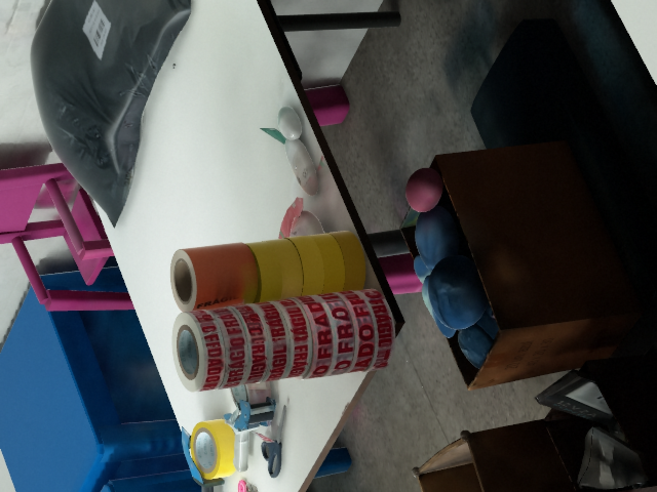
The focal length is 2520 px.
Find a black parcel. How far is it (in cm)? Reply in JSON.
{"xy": [106, 90], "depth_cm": 531.9}
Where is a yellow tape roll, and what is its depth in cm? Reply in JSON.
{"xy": [272, 288], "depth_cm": 446.9}
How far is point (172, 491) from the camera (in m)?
6.031
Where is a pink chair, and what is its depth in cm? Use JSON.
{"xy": [92, 257], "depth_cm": 584.2}
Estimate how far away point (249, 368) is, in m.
4.362
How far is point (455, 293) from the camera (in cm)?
486.4
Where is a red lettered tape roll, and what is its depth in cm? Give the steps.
Position in the image: (236, 334)
Edge pixels: (226, 307), (232, 387)
Size in pixels = sqrt((232 - 226)**2 + (387 - 307)**2) = 80 px
Actual size ~ 13.9 cm
Depth = focal length * actual size / size in pixels = 2520 * 13.9 / 80 = 437.9 cm
